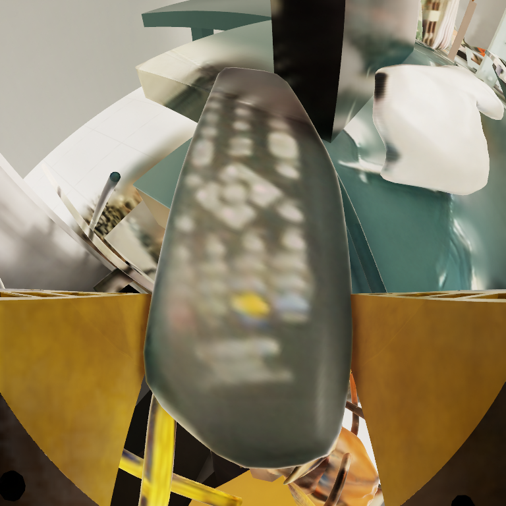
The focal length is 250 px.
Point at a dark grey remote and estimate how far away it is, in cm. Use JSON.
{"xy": [249, 339], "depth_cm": 6.3}
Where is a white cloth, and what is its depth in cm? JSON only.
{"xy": [414, 104], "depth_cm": 10.4}
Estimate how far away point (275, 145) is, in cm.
8.9
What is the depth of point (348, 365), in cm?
6.2
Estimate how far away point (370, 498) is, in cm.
9.2
